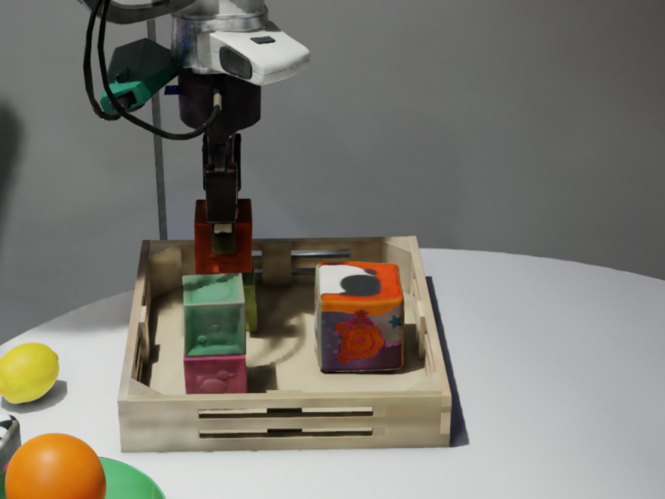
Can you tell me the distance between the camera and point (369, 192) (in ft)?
6.826

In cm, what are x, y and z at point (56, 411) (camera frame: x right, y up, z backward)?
(-24.6, -14.5, -126.0)

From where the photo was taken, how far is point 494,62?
6.453 feet

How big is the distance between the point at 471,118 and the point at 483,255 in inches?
20.04

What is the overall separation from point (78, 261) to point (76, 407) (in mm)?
955

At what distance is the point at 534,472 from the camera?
118.8 centimetres

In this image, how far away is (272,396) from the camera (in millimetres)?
1188

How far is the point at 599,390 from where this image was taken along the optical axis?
4.269ft

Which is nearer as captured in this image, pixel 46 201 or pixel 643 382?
pixel 643 382

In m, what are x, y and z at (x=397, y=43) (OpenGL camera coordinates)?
(0.090, 0.286, -1.972)

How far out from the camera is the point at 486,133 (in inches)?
79.36

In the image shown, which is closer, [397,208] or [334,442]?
[334,442]

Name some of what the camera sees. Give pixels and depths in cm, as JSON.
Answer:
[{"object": "multicoloured block", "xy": [368, 334], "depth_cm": 128.8}, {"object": "green cube", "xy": [223, 325], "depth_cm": 122.3}, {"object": "yellow fruit", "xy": [23, 383], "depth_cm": 124.1}]

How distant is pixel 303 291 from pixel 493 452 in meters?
0.319

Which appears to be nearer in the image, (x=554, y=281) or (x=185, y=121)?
(x=185, y=121)

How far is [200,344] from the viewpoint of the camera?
1230 mm

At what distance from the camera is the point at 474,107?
2.000 metres

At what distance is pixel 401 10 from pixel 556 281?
0.604 meters
